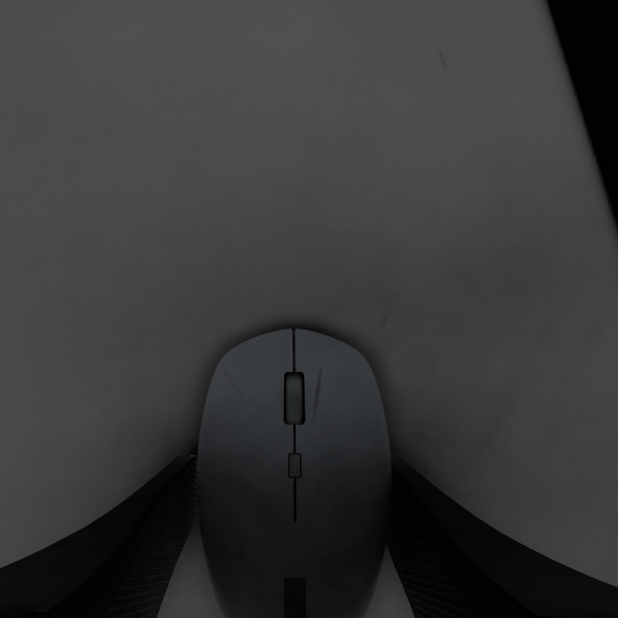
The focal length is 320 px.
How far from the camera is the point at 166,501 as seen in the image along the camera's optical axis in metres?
0.081

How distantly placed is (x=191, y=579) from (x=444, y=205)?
170 mm

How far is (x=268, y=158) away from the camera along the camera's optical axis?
129 mm

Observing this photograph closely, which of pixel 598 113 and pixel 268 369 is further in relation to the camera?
pixel 598 113

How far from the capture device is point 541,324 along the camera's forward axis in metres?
0.129

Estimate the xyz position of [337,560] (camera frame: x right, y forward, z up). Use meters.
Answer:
(0.007, 0.082, -0.067)

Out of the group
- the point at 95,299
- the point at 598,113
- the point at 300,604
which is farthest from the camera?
the point at 598,113

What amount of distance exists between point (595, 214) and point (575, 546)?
0.127 meters

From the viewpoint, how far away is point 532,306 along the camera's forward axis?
0.129 metres

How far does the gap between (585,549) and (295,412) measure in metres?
0.122

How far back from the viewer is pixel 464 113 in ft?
0.452

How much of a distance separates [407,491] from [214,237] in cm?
10.8

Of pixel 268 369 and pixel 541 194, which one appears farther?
pixel 541 194

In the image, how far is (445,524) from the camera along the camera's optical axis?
0.237ft

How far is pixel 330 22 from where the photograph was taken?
0.454 feet

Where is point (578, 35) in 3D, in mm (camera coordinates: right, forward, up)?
(108, 142, 110)

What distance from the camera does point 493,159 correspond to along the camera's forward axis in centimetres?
13.6
